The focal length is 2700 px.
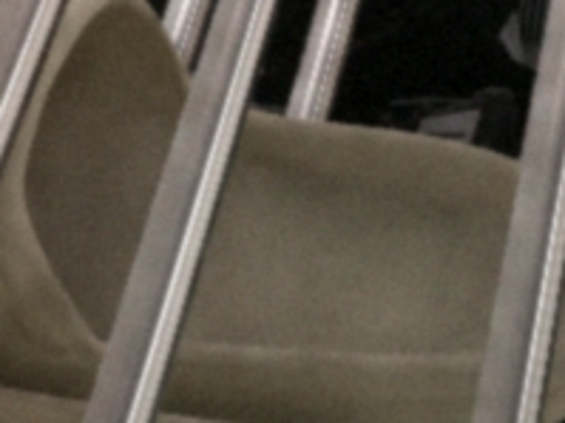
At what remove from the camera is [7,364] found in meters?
0.592

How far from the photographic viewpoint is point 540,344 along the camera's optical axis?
452 millimetres

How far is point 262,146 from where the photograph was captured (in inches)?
25.77

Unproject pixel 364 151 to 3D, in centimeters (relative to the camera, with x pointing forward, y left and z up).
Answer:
(64.8, -2.0, 1.4)

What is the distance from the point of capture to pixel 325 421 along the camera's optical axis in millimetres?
602

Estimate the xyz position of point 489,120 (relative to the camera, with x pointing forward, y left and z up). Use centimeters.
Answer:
(74.1, -5.7, 2.5)

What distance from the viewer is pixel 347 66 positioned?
2.684 feet

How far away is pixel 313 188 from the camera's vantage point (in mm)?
651

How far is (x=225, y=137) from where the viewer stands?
1.573ft

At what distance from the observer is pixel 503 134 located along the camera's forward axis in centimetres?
73.4

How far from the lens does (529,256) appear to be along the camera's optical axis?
1.525ft
